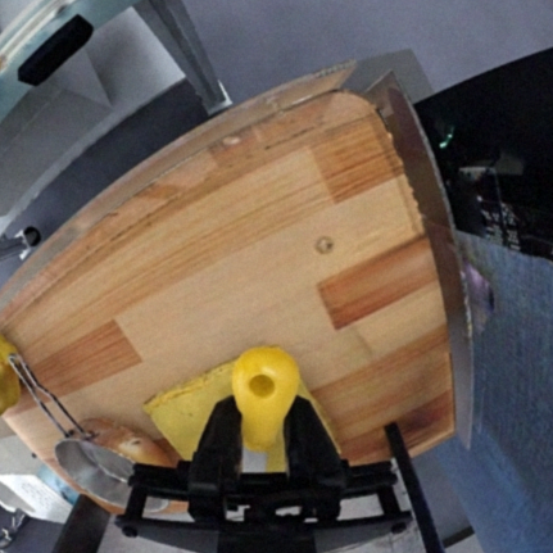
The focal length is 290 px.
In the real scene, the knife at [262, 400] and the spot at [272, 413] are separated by 0.9 centimeters, point to point.
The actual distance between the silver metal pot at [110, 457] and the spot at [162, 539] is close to 17.0 centimeters.
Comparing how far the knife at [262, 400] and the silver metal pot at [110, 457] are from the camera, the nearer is the knife.
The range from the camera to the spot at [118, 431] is 15.8 centimeters.
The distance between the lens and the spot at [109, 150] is 57.8 centimeters.
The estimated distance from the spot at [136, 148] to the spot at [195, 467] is 69.9 centimeters.
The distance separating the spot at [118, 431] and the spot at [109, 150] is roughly 66.7 centimeters.
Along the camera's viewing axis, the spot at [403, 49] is 52.9 centimeters out.
